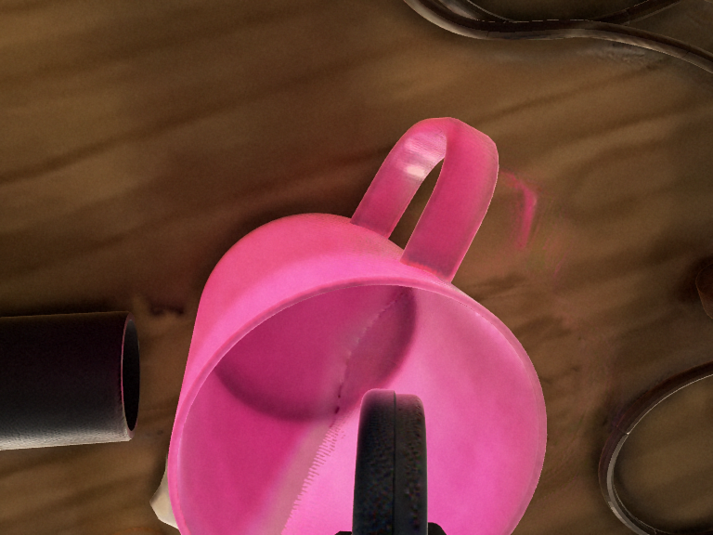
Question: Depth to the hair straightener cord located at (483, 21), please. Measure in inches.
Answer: 7.8 in

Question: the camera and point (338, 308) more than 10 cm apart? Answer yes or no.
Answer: yes

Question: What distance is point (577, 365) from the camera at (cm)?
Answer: 25.5 cm

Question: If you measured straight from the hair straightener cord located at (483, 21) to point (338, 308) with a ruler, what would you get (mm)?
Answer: 105 mm

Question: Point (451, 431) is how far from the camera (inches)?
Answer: 7.3 in

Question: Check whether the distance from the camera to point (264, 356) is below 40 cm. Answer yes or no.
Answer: yes

